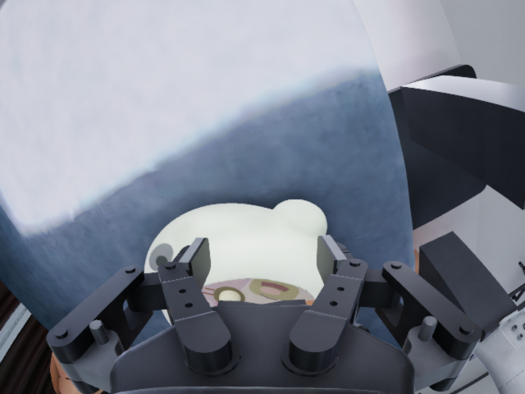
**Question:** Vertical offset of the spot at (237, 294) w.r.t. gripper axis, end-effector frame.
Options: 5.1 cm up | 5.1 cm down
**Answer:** 5.1 cm down

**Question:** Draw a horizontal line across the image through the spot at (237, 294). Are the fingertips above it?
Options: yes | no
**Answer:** yes

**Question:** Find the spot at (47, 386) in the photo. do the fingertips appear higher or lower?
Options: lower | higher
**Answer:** higher

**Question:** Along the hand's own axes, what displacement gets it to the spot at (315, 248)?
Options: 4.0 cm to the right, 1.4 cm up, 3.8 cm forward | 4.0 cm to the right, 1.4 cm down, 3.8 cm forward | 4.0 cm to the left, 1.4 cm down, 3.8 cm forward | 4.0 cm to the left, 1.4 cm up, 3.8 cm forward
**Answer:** 4.0 cm to the right, 1.4 cm down, 3.8 cm forward

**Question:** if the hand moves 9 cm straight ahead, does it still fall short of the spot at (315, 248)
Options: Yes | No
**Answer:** No

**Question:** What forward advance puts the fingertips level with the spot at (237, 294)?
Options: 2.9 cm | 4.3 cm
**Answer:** 2.9 cm

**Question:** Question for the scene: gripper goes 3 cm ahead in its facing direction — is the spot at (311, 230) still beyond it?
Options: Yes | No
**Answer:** Yes

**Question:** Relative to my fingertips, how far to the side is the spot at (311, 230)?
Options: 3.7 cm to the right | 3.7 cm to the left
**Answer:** 3.7 cm to the right

